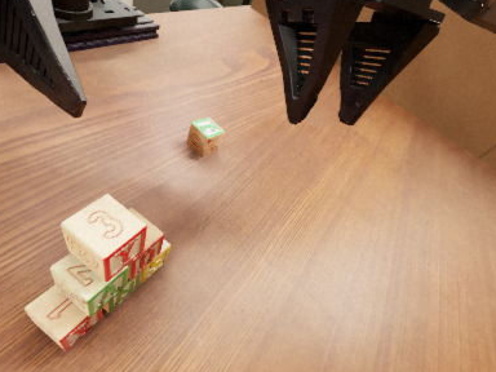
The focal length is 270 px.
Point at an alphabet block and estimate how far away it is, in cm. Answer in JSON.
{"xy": [102, 248], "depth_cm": 13.7}
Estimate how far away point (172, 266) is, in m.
0.241
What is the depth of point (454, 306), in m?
0.332
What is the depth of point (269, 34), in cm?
67.0
